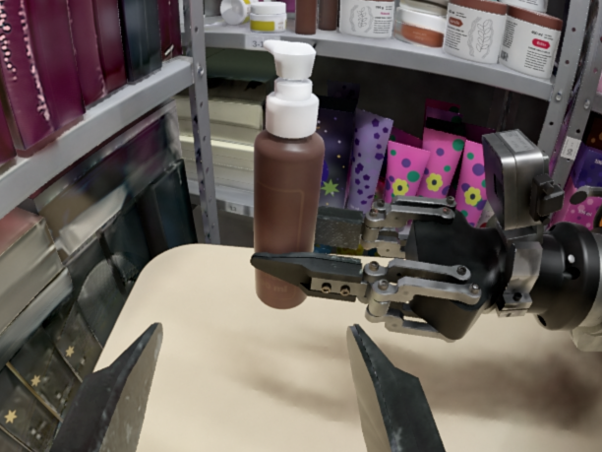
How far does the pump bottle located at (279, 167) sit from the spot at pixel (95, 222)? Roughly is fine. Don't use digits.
thirty-one centimetres

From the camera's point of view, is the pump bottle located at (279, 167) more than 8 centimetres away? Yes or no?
yes

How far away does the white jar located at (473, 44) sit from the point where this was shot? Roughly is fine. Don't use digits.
forty-nine centimetres

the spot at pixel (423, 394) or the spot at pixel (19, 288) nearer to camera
the spot at pixel (423, 394)

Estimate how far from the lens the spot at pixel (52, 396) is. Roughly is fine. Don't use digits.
thirty-five centimetres

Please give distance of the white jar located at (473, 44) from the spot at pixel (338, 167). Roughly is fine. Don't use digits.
thirty-four centimetres

